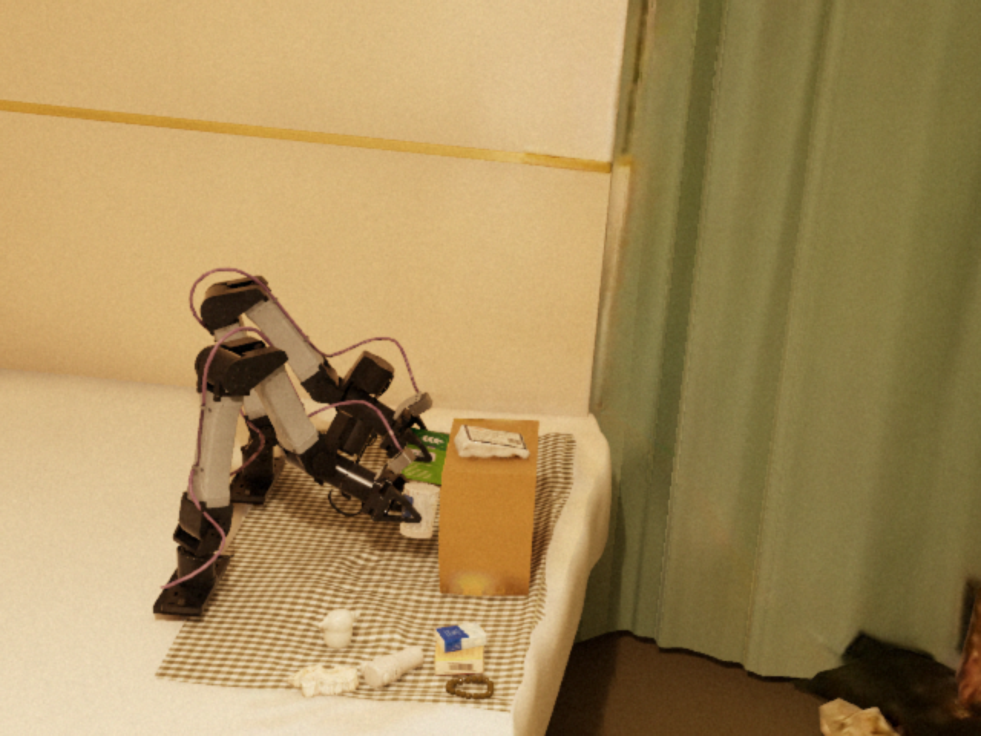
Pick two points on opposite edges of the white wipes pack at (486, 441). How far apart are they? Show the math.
Actual size ≈ 12.2 cm
Opposite edges: (454, 441), (524, 443)
Size in the image = √((524 - 454)² + (443 - 441)²) = 70 px
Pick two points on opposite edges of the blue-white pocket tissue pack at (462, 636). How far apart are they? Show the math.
Actual size ≈ 7.8 cm
Opposite edges: (437, 641), (485, 633)
Size in the image = √((485 - 437)² + (641 - 633)²) = 49 px
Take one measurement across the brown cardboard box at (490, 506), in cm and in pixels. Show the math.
Actual size ≈ 15.8 cm
Opposite edges: (440, 504), (533, 509)
Size in the image = √((533 - 440)² + (509 - 504)²) = 93 px
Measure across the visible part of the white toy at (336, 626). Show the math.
Actual size ≈ 6.5 cm
Opposite edges: (329, 646), (343, 608)
Size in the image = √((343 - 329)² + (646 - 608)²) = 40 px
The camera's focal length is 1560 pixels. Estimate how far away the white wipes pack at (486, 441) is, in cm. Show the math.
Depth = focal length · actual size / size in the image = 1560 · 12.2 / 70 = 271.9 cm
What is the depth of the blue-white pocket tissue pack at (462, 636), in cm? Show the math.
Depth = focal length · actual size / size in the image = 1560 · 7.8 / 49 = 248.3 cm
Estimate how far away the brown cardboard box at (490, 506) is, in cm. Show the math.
Depth = focal length · actual size / size in the image = 1560 · 15.8 / 93 = 265.0 cm
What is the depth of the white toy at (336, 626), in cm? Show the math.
Depth = focal length · actual size / size in the image = 1560 · 6.5 / 40 = 253.5 cm
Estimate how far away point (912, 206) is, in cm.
325.6
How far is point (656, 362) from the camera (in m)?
3.567
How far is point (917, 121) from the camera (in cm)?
320.0
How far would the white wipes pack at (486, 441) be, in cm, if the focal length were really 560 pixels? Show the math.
Depth = focal length · actual size / size in the image = 560 · 12.2 / 70 = 97.6 cm
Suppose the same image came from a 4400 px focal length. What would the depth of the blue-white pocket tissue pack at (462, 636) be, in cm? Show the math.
Depth = focal length · actual size / size in the image = 4400 · 7.8 / 49 = 700.4 cm
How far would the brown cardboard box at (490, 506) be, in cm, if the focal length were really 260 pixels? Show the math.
Depth = focal length · actual size / size in the image = 260 · 15.8 / 93 = 44.2 cm
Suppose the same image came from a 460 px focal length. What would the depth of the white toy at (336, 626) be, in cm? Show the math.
Depth = focal length · actual size / size in the image = 460 · 6.5 / 40 = 74.8 cm
